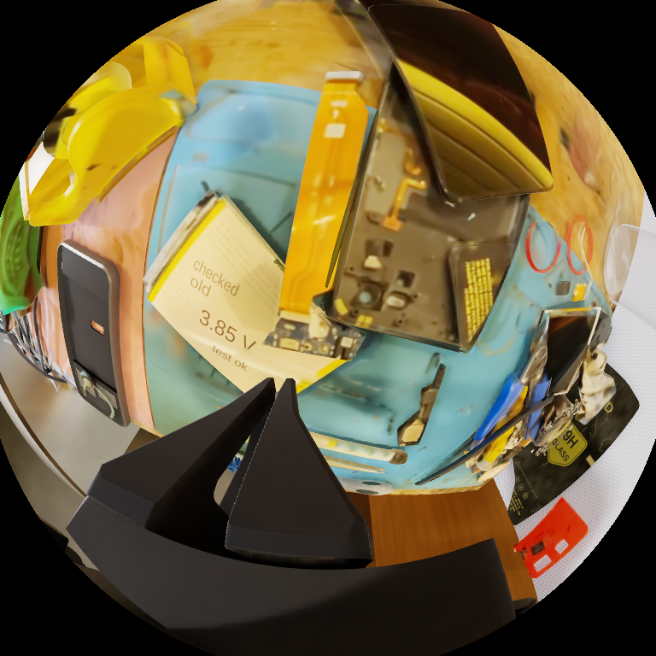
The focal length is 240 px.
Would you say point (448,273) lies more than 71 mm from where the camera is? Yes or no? yes
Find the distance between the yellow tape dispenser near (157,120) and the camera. 52 mm
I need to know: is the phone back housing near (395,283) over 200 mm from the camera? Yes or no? no
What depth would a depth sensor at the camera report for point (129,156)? 63 mm
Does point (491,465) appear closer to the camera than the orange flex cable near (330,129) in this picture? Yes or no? no
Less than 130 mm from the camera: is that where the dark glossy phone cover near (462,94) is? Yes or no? yes
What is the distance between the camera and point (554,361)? 110 mm
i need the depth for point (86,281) 89 mm
